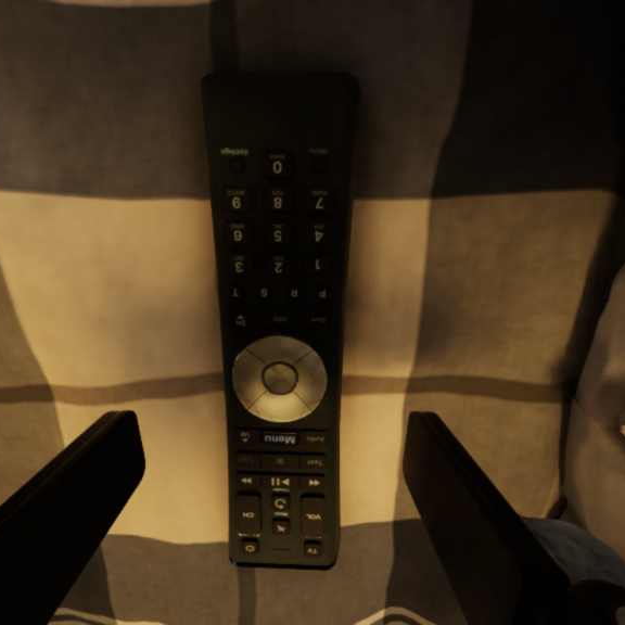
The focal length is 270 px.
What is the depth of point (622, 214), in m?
0.099
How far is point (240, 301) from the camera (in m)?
0.090
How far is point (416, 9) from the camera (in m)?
0.081
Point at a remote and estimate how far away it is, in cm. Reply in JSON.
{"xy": [276, 392], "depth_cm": 9.7}
